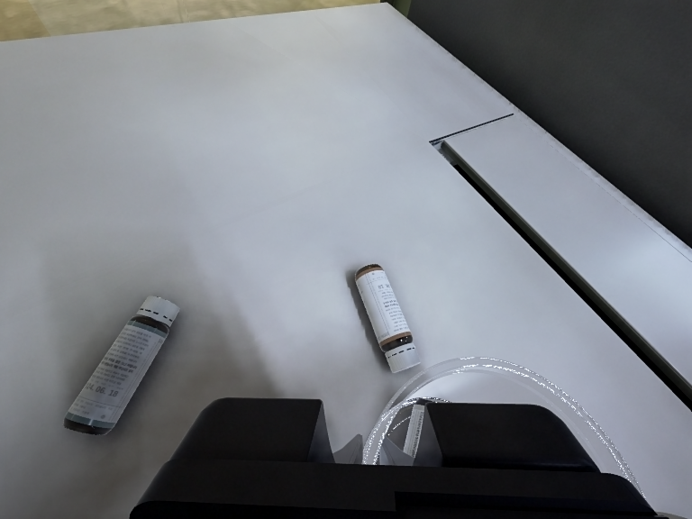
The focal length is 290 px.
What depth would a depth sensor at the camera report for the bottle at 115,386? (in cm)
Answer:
16.4
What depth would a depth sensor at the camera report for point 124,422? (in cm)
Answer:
17.5
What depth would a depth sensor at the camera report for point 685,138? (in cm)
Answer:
29.5
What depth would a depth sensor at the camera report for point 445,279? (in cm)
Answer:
25.4
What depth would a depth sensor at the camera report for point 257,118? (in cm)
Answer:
32.6
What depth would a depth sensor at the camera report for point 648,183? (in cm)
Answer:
33.2
